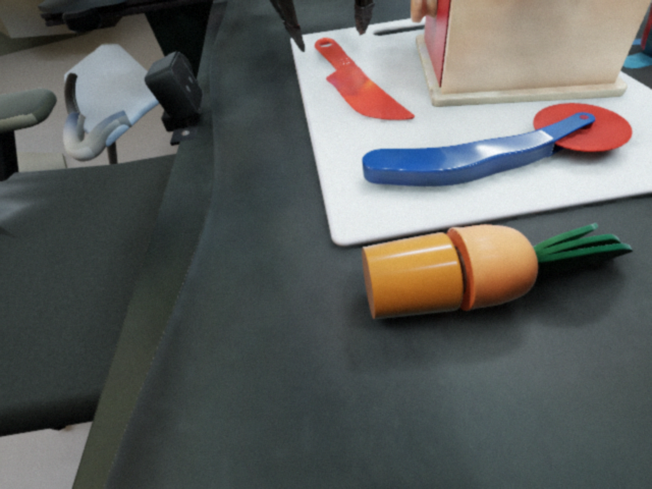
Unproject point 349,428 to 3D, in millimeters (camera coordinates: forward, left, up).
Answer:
(158, -10, -77)

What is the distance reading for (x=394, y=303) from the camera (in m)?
0.168

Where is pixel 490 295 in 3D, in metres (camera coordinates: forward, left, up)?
(0.168, -0.073, -0.023)

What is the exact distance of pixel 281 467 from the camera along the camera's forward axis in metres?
0.151

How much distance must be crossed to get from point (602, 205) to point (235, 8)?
60.3 cm

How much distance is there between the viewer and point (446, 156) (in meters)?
0.246

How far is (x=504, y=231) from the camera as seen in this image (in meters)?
0.174

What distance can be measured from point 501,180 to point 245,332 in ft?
0.612

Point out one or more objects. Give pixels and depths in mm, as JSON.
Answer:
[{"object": "red handled utensil", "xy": [383, 103], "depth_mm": 323}, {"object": "blue handled utensil", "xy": [437, 165], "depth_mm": 241}]

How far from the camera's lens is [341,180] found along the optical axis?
0.869 feet

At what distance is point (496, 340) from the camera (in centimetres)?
17.8

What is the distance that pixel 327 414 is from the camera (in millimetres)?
163

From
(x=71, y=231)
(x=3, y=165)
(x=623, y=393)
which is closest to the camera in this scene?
(x=623, y=393)

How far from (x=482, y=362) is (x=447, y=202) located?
0.343ft

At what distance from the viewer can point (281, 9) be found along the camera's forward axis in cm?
36.2

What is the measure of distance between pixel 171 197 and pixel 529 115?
0.281 m

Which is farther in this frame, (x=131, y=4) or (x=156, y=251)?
(x=131, y=4)

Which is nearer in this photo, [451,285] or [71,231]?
[451,285]
